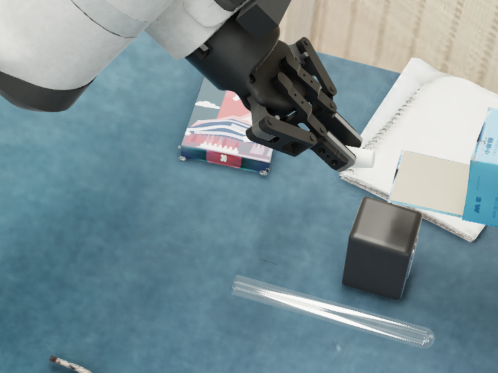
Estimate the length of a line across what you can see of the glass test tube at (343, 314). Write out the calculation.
True span ≈ 19.2 cm
Edge pixels: (233, 283), (434, 340)
Apparent span = sqrt((434 - 233)^2 + (340 - 283)^2) = 209 px
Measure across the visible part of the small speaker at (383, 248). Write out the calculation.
True span ≈ 6.4 cm
Edge pixels: (348, 238), (413, 257)
Apparent span = sqrt((413 - 348)^2 + (257 - 238)^2) = 68 px
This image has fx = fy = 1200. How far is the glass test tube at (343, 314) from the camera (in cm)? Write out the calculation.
Distance = focal length * true span / apparent span = 1200 * 19.2 / 209 = 110.2 cm
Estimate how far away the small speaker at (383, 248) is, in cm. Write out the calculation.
Distance = focal length * true span / apparent span = 1200 * 6.4 / 68 = 112.9 cm
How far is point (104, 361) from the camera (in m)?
1.077
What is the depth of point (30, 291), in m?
1.133
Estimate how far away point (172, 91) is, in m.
1.360
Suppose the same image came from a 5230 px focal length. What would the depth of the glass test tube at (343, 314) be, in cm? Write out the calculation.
Distance = focal length * true span / apparent span = 5230 * 19.2 / 209 = 480.5 cm
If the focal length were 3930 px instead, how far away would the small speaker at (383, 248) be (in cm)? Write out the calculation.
Distance = focal length * true span / apparent span = 3930 * 6.4 / 68 = 369.9 cm
